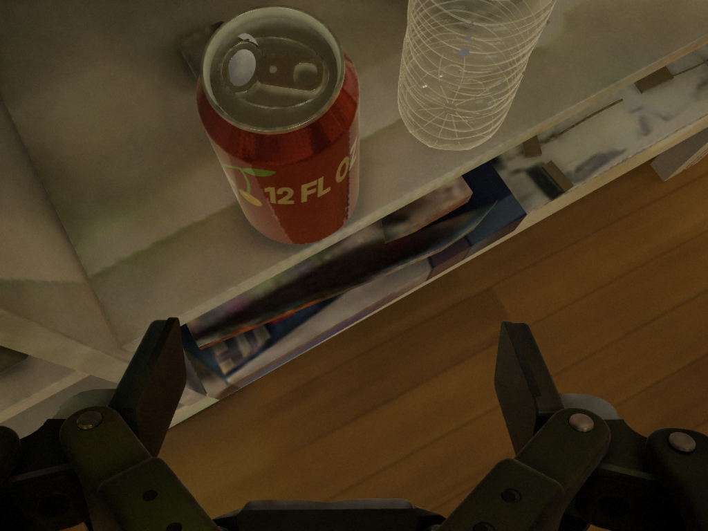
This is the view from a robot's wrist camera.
how much further forward from the fingertips to the red soda can at pixel [309, 189]
I need it in inches. Return JSON.
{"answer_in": 3.9}

the surface at [203, 207] less than 15 inches from the end effector fingertips
Return JSON.
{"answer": true}

Suppose you drive the end effector forward by 14 inches. Would you still come up short of the surface at [182, 407]? Return JSON.
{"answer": false}

